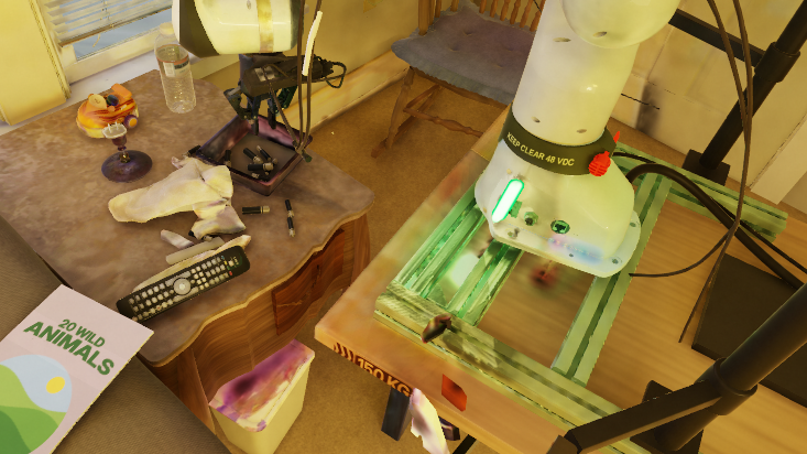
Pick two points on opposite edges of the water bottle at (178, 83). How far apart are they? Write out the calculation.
True span ≈ 17.0 cm
Edge pixels: (167, 35), (185, 112)
Span in pixels = √((185 − 167)² + (112 − 35)²) = 79 px
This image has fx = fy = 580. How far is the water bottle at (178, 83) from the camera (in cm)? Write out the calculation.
Depth = focal length × true span / span in pixels = 580 × 17.0 / 79 = 124.8 cm
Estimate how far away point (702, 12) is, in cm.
201.6
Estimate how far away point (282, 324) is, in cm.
111.6
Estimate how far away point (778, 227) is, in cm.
84.9
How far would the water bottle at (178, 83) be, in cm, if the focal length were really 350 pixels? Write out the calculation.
Depth = focal length × true span / span in pixels = 350 × 17.0 / 79 = 75.3 cm
